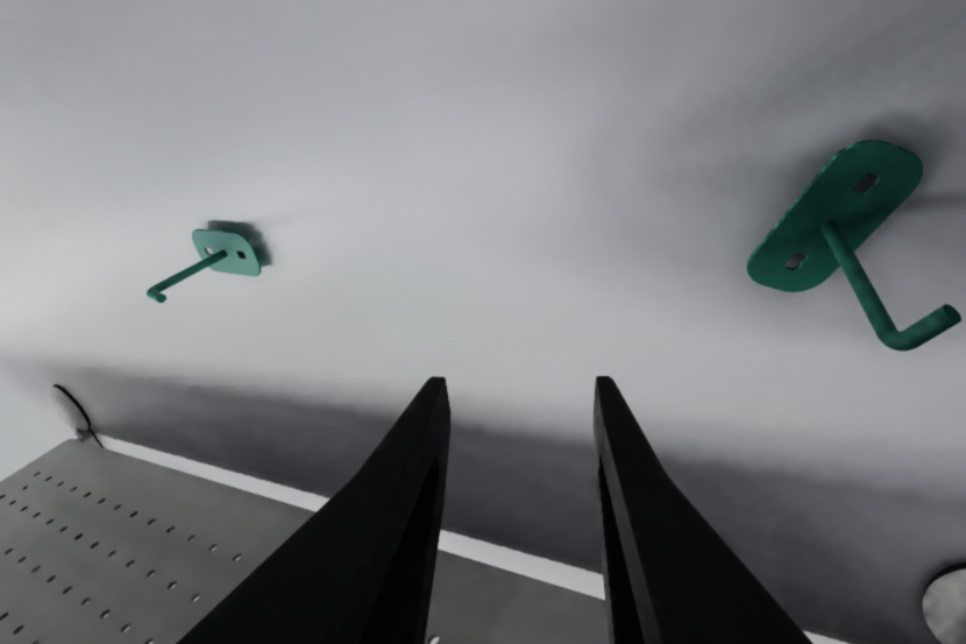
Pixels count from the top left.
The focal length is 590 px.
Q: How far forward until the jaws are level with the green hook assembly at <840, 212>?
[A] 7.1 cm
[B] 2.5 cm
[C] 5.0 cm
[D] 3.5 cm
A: D
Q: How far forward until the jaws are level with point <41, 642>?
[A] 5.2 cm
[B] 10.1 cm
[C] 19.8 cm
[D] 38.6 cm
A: A
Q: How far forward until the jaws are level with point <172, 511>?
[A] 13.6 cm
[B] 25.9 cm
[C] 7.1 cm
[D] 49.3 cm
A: A
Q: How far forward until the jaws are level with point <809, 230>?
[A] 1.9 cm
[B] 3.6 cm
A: B
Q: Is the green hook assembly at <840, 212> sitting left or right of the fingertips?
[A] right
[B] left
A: A
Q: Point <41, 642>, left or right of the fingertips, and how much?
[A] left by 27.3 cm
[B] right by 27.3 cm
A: A
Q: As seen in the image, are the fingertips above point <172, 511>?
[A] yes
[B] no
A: A
